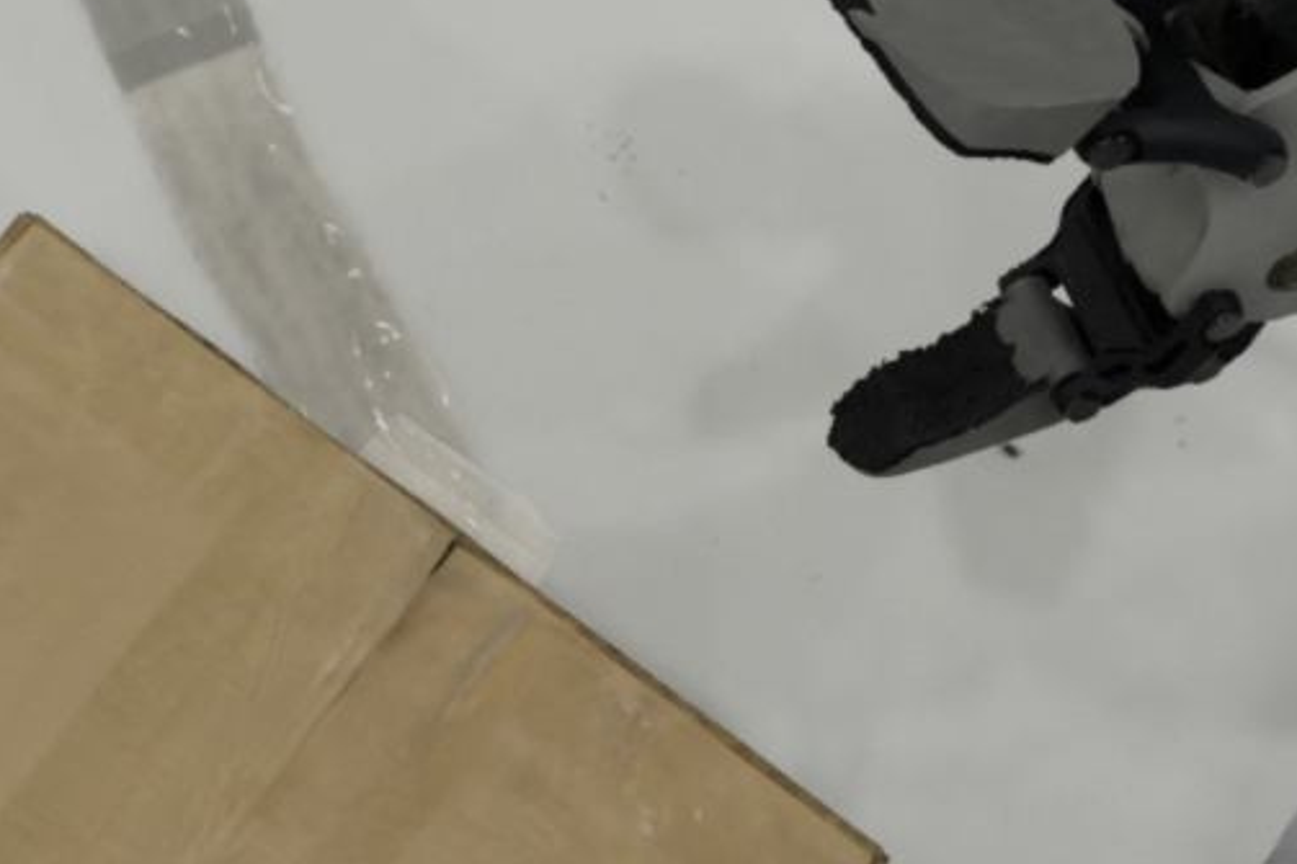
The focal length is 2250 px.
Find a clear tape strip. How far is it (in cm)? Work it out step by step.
Location: (305, 256)
Edge pixels: (232, 310), (360, 239)
Size in the image = sqrt((360 - 232)^2 + (310 - 239)^2) = 146 px
Physical size ≈ 4.4 cm
Distance = focal length * physical size / size in the image = 2250 * 4.4 / 146 = 67.8 cm
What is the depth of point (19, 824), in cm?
46.5
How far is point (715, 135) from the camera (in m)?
0.68
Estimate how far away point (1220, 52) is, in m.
0.41
